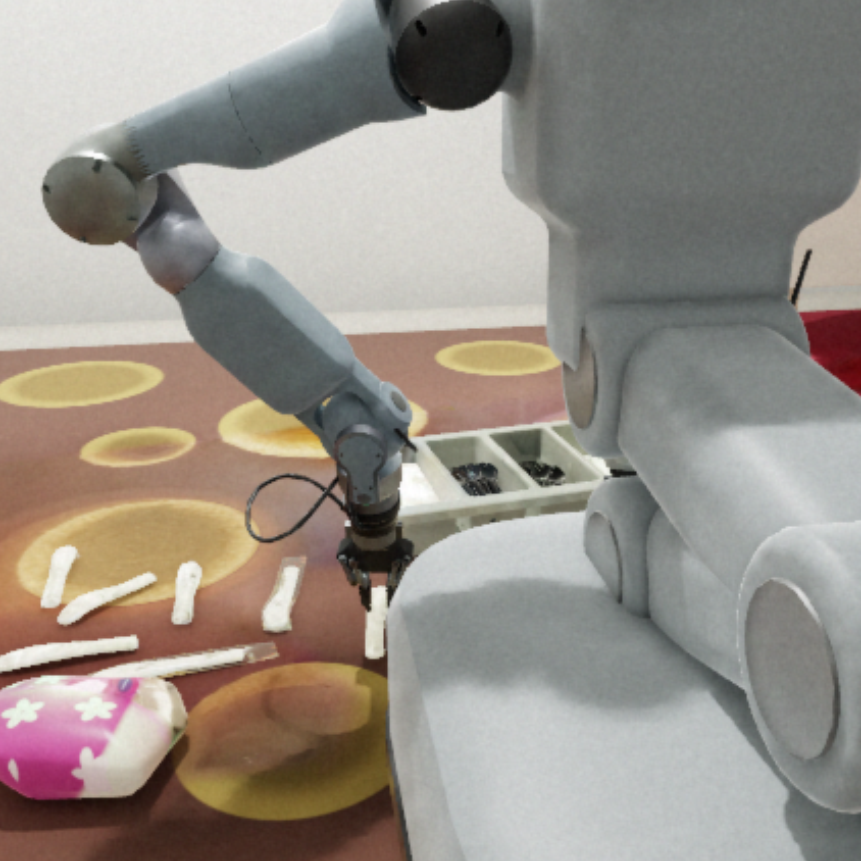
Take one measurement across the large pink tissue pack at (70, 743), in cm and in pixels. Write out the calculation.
True size ~ 12.9 cm
Opposite edges: (70, 675), (70, 797)
Apparent size = 797 - 675 = 122 px
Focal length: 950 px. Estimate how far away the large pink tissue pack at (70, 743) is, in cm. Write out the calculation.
Depth = focal length * true size / apparent size = 950 * 12.9 / 122 = 100.5 cm
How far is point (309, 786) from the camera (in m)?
0.99
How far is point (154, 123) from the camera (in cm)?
83.2
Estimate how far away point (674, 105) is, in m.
0.77
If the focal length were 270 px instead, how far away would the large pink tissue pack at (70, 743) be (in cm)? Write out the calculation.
Depth = focal length * true size / apparent size = 270 * 12.9 / 122 = 28.5 cm
